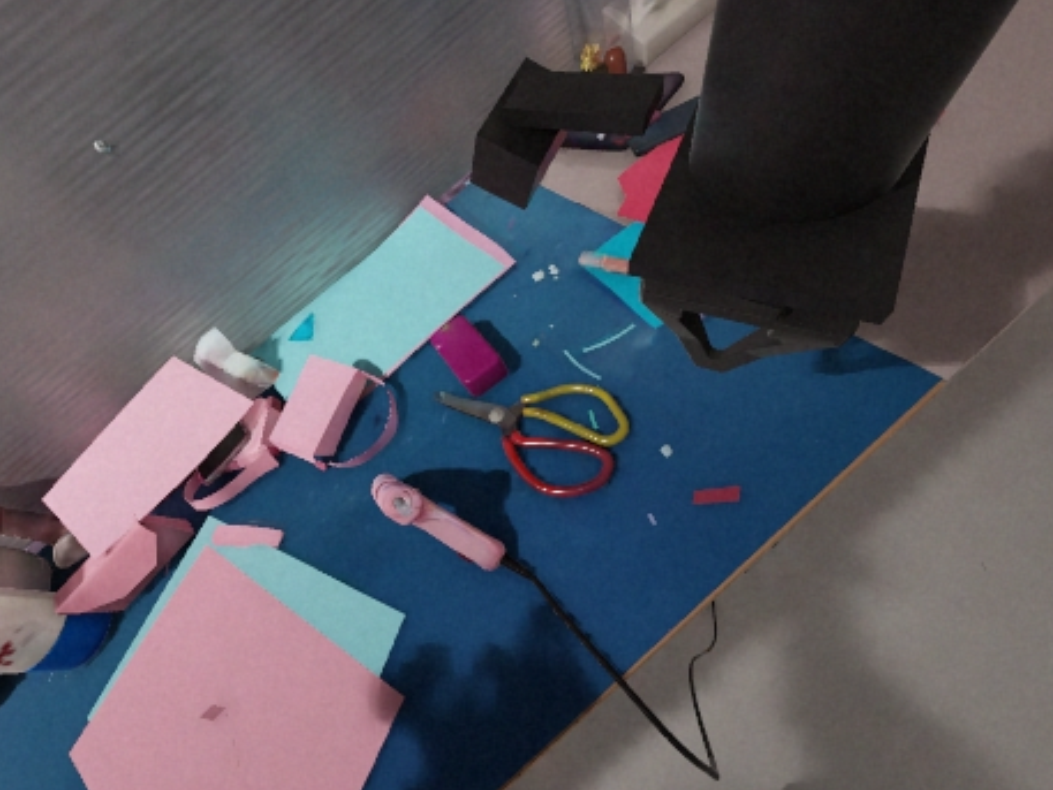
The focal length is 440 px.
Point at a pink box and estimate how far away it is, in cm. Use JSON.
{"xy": [307, 431], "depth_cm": 45.9}
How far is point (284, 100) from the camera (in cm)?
47.8
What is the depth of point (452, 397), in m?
0.445
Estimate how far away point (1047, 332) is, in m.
0.915
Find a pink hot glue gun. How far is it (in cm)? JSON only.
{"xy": [399, 494], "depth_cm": 30.7}
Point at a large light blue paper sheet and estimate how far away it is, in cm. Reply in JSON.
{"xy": [365, 330], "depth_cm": 55.5}
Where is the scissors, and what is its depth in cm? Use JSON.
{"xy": [508, 429], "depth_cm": 40.2}
